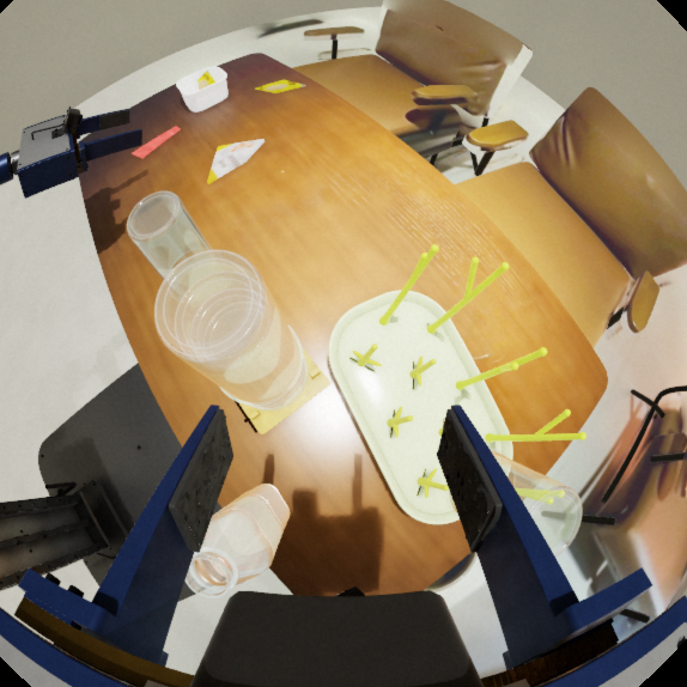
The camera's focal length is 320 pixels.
### what depth is the drying rack near (385, 358) at
I need it in inches. Answer in JSON.
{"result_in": 15.3}

### distance from camera to point (236, 679), in inches? Answer in JSON.
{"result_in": 0.5}

### Compute the depth of point (511, 633) in camera coordinates. I need it in inches. Answer in JSON.
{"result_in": 2.0}

### How far is point (511, 633) located from the drying rack near (385, 358), in inches? Answer in JSON.
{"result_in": 13.5}

### From where this photo was taken, how far away is the white plastic bin near (201, 98), in inches? Answer in JSON.
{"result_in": 20.2}

### i need the depth for the yellow cup holder near (266, 418)
I need it in inches. Answer in JSON.
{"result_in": 14.9}

